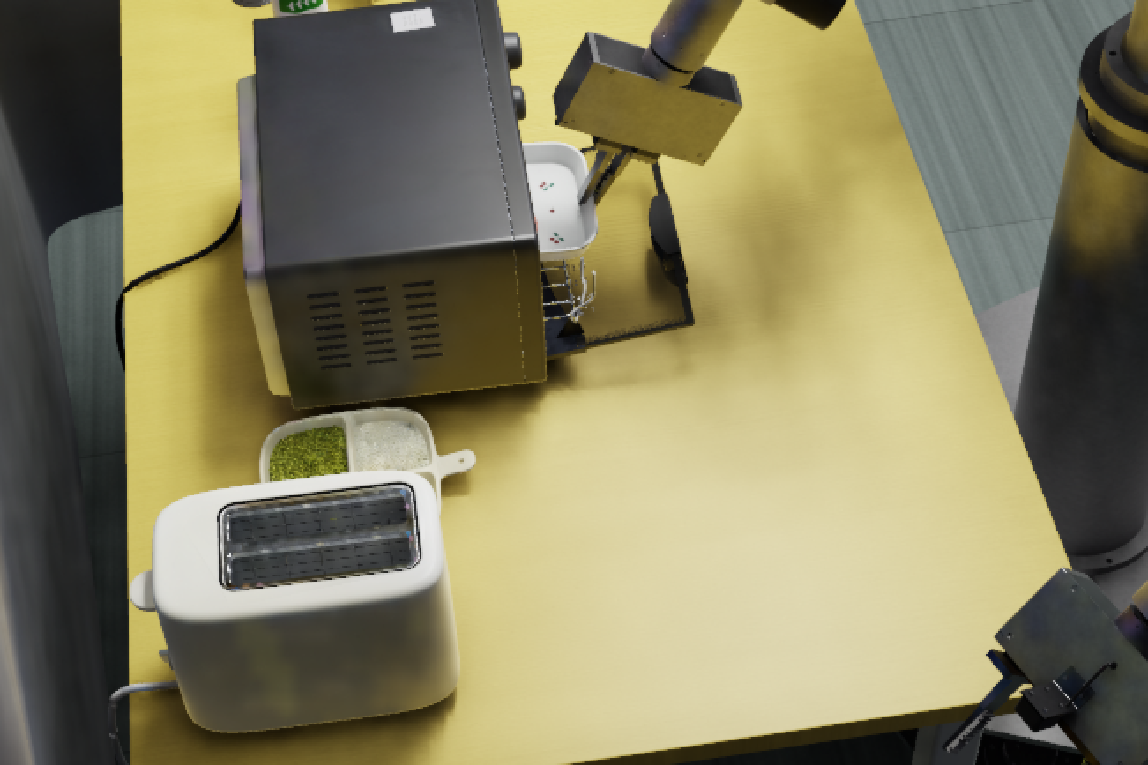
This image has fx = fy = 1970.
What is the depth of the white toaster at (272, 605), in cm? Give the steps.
Actual span ≈ 21.9 cm
Endpoints: (158, 620), (449, 583)
Span in pixels = √((449 - 158)² + (620 - 583)²) = 293 px
Distance from the camera = focal length · actual span / span in pixels = 1970 · 21.9 / 293 = 147.2 cm
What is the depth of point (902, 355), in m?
1.797
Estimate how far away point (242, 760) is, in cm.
157.9
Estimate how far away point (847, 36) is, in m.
2.075
